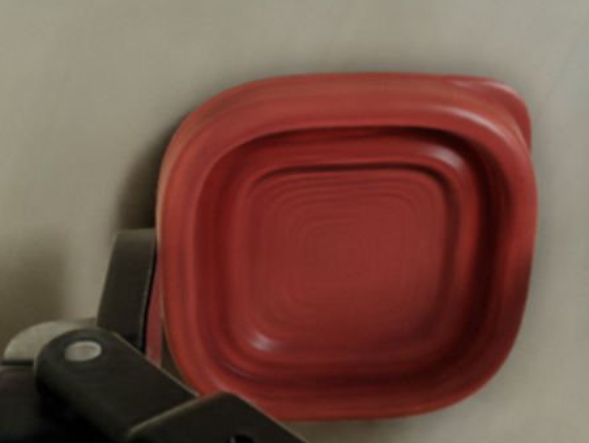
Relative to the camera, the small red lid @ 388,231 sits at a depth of 7 inches.
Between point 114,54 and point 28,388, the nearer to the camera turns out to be point 28,388.
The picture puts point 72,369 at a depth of 4 inches.
